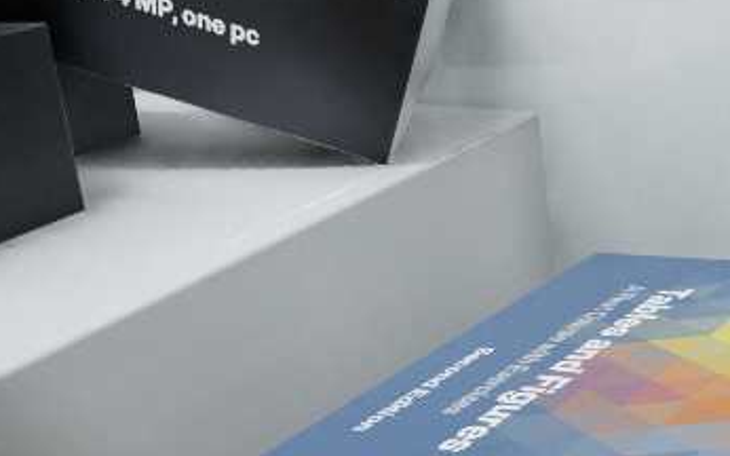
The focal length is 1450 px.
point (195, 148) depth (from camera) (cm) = 67.0
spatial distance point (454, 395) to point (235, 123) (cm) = 31.3
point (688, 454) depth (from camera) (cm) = 36.3
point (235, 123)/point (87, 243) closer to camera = point (87, 243)
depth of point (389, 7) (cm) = 56.1
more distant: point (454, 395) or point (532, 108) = point (532, 108)
